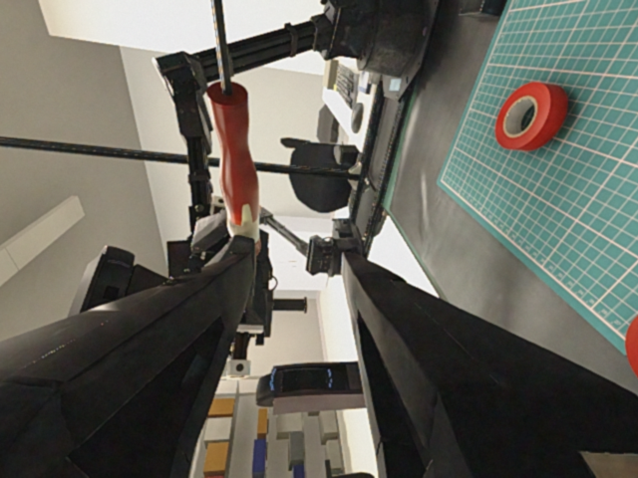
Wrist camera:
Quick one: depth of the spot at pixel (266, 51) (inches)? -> Estimated at 17.6 in.
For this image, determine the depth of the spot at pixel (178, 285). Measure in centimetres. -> Close to 7.3 cm.
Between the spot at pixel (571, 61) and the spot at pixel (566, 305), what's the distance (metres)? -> It's about 0.208 m.
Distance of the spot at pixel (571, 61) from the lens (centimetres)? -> Close to 23.8 cm.
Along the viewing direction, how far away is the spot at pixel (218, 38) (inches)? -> 3.1 in, roughly.
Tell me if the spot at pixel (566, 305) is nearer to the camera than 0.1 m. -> No
